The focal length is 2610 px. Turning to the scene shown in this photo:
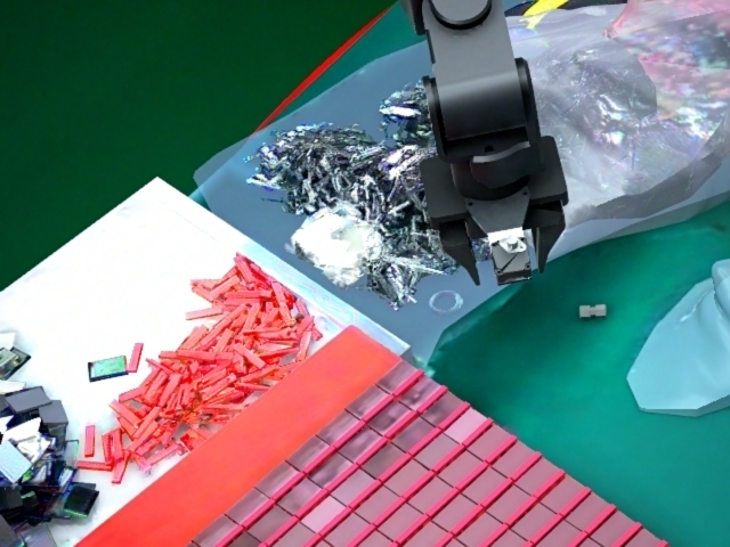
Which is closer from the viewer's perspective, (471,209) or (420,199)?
(471,209)

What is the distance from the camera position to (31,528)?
1869mm

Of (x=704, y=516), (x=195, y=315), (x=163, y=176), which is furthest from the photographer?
(x=163, y=176)

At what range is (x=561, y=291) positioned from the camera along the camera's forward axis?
1.995m

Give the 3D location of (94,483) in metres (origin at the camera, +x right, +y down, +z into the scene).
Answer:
(-0.197, 0.153, 1.895)

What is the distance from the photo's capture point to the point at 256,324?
1979 millimetres

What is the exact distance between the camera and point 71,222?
3319 millimetres

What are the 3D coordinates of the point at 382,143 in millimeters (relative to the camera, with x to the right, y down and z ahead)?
(14, -107, 2135)

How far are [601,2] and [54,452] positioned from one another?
62.7cm

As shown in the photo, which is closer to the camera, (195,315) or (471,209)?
(471,209)

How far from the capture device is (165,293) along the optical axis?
6.665ft

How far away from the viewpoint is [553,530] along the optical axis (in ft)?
5.896

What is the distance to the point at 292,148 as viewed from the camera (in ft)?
6.994

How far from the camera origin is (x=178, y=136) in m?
3.411

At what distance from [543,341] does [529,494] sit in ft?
0.573

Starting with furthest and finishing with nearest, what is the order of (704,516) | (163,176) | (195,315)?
(163,176) > (195,315) > (704,516)

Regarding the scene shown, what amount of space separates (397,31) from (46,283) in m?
0.401

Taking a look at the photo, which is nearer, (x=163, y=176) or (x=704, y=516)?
(x=704, y=516)

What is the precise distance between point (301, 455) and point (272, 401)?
0.058 m

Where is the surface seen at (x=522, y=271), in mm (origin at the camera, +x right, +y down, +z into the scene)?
(111, -1, 1829)

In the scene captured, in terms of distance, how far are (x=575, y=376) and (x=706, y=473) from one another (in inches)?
5.39

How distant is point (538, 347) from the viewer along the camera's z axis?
195.6 centimetres

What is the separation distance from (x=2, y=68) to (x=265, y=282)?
162.0 centimetres
